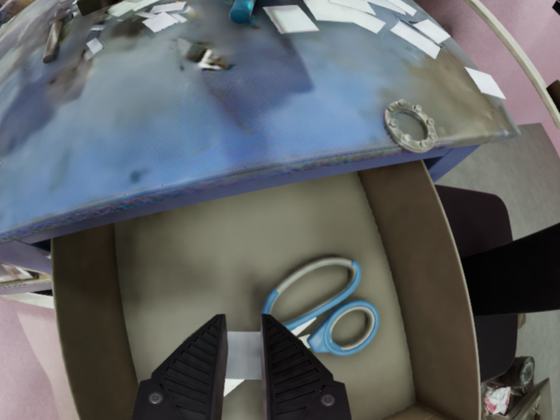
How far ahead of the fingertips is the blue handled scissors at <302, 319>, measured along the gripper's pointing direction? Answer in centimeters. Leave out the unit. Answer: 3.9
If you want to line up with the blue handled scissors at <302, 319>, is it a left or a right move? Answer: right
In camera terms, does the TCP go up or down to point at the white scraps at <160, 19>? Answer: up
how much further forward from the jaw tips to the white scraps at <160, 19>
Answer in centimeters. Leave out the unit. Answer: 3.9
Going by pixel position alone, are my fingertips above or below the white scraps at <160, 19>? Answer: below
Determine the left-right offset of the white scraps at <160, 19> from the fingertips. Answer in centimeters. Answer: left by 4.1
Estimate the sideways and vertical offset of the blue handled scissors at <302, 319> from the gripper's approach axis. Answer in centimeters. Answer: right by 3.9 / down by 3.0
